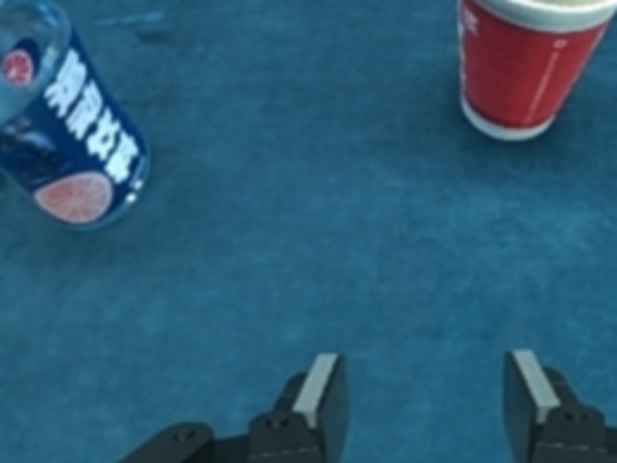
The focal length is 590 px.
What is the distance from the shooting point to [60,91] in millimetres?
231

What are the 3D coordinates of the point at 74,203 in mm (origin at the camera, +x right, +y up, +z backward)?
(-118, 17, -285)

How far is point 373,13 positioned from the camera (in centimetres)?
35.7

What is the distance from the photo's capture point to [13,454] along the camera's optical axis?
0.28m

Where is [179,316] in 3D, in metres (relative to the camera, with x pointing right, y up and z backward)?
(-0.066, -0.042, -0.295)

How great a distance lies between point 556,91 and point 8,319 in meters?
0.32

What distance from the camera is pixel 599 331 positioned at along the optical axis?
257 millimetres

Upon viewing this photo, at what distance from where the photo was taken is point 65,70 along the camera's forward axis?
229mm

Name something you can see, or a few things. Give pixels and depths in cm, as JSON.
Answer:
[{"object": "blue bottle", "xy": [53, 122], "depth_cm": 23.7}, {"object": "red paper cup", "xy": [518, 58], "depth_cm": 23.5}]

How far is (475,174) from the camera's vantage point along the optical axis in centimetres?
30.0

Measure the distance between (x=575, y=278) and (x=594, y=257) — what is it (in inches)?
0.64

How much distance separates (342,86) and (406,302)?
0.440ft

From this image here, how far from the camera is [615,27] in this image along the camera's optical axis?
330 millimetres

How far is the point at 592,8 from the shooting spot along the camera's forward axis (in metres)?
0.20
